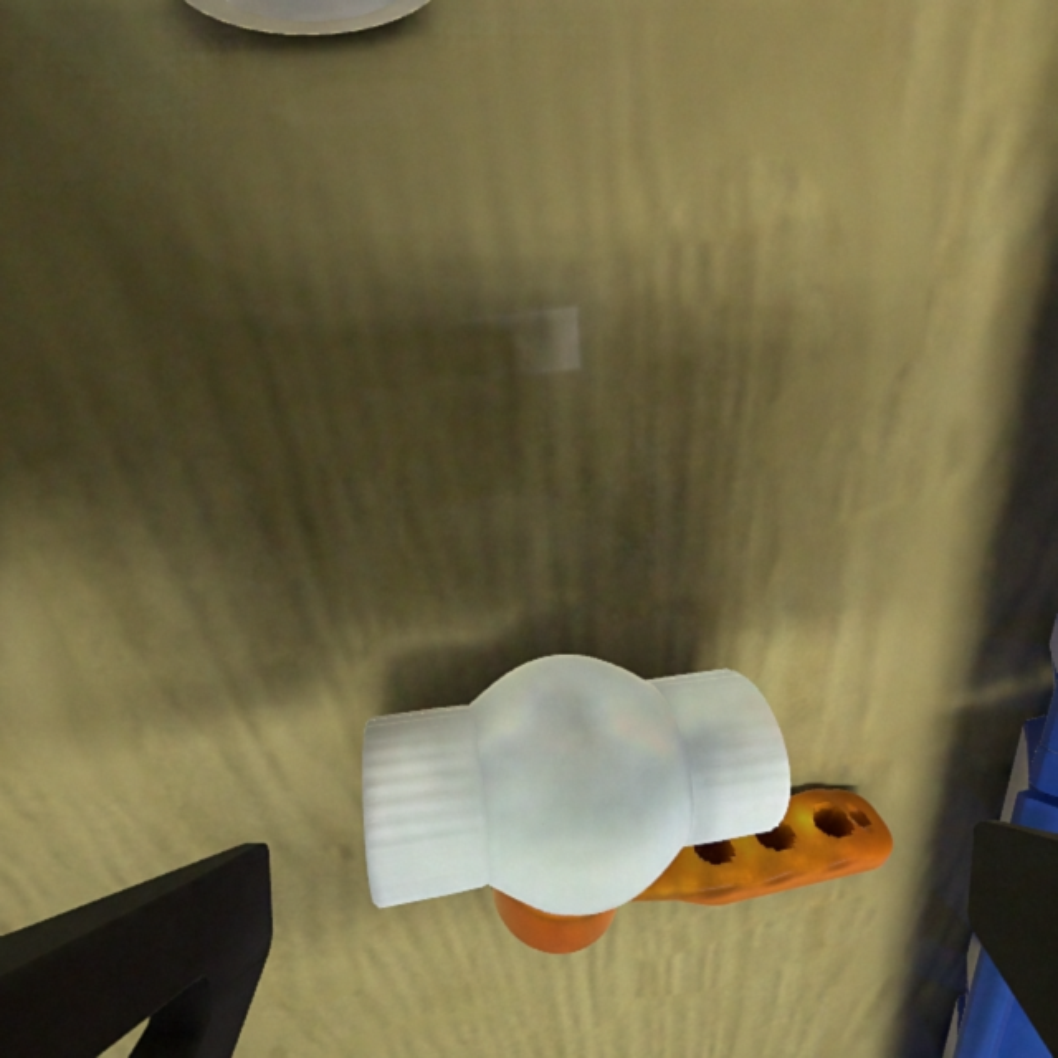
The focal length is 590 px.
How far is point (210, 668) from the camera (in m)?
0.110
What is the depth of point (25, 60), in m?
0.075
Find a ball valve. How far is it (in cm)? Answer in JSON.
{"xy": [696, 766], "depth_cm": 9.7}
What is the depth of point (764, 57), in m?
0.090
